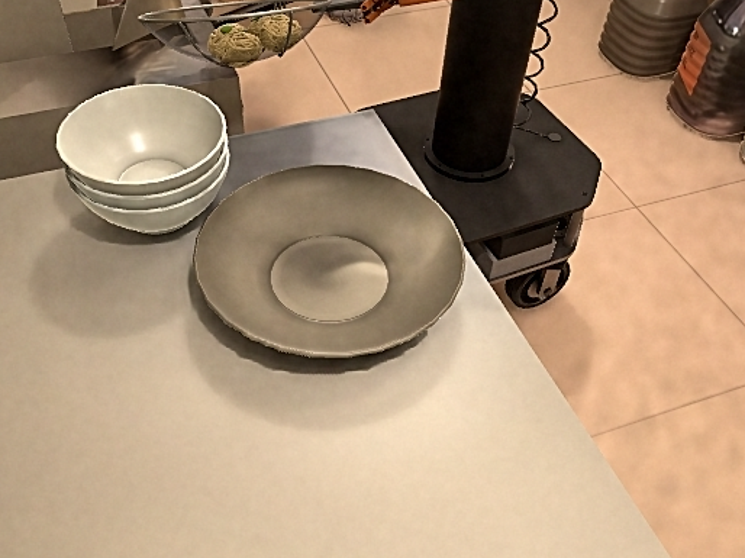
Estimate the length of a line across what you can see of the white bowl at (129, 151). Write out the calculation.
Actual size ≈ 16.8 cm
Edge pixels: (56, 139), (224, 139)
Size in pixels = 224 − 56 = 168 px
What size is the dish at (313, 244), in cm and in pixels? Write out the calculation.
Actual size ≈ 26.9 cm
Edge pixels: (192, 261), (464, 261)
Size in pixels = 464 − 192 = 272 px
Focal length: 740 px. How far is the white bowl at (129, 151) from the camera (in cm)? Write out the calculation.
Distance = focal length × actual size / size in pixels = 740 × 16.8 / 168 = 74.0 cm
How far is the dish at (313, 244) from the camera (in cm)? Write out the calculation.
Distance = focal length × actual size / size in pixels = 740 × 26.9 / 272 = 73.2 cm
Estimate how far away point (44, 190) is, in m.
0.853
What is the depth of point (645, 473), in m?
1.526
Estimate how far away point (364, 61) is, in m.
2.510
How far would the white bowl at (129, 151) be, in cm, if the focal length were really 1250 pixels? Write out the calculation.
Distance = focal length × actual size / size in pixels = 1250 × 16.8 / 168 = 125.0 cm
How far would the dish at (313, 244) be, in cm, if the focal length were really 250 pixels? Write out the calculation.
Distance = focal length × actual size / size in pixels = 250 × 26.9 / 272 = 24.7 cm
